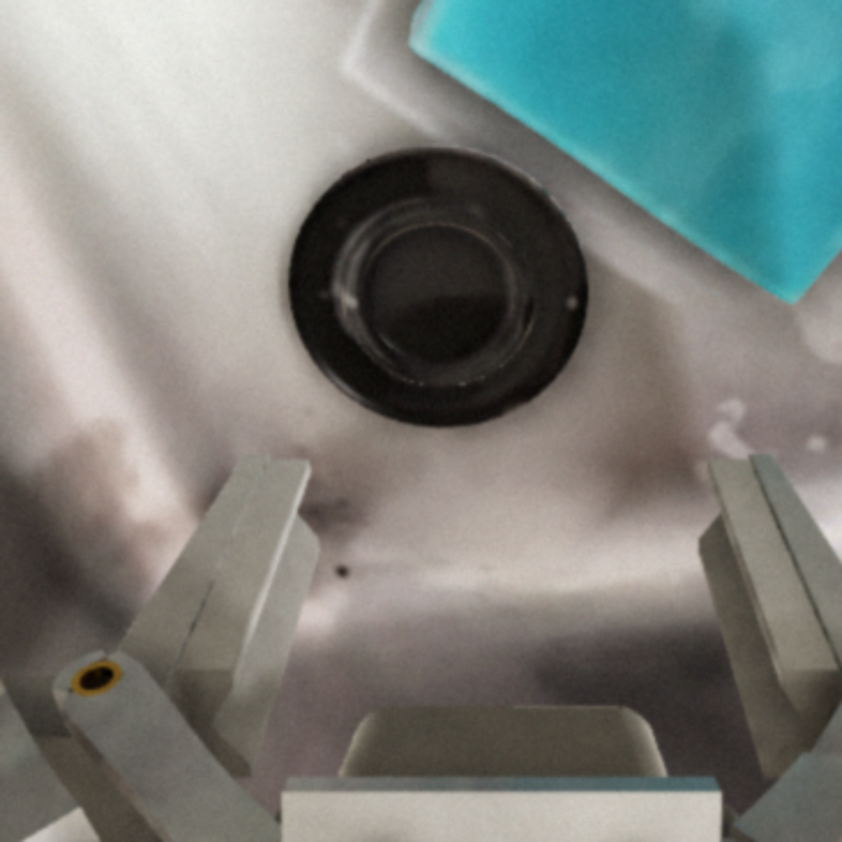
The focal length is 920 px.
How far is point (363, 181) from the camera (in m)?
0.235
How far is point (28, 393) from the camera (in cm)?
22.7
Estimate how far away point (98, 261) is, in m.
0.237
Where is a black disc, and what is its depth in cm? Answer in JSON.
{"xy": [487, 310], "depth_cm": 25.5}
